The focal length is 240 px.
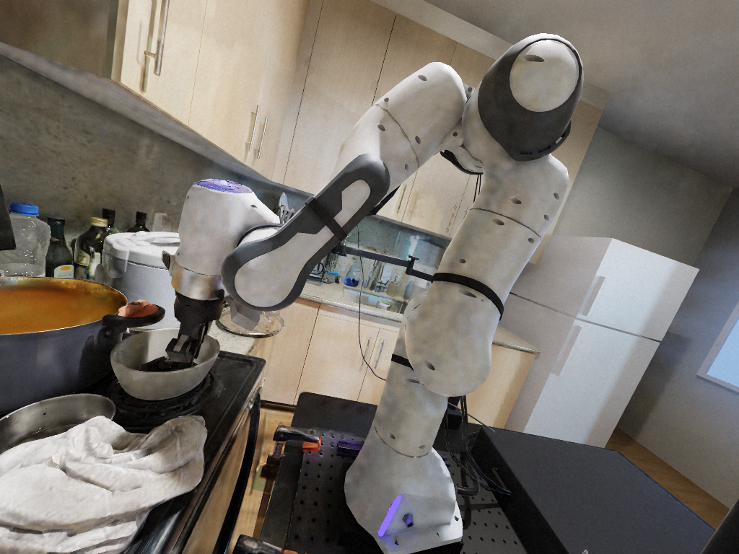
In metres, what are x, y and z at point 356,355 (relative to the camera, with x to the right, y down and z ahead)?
(-0.083, 0.519, 1.578)

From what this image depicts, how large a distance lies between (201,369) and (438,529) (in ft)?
1.636

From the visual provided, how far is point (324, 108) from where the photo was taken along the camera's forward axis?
4.953 ft

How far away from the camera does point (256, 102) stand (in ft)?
3.517

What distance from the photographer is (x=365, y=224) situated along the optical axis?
198.5cm

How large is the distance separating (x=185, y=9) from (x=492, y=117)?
32.11 inches

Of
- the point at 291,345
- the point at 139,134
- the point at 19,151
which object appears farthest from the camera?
the point at 291,345

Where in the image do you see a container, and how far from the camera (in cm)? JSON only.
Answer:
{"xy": [93, 270], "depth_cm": 60.3}

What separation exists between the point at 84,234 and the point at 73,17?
0.537m

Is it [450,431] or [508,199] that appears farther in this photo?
[450,431]

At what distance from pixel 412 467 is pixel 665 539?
0.601 m

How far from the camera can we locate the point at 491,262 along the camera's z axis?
0.323 m

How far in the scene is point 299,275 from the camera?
307 millimetres

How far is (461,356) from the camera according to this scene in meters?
0.275

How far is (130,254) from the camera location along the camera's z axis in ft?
1.960

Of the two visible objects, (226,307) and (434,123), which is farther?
(226,307)

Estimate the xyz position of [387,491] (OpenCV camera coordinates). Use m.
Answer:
(0.029, 0.340, 0.380)

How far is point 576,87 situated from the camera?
24.7 centimetres
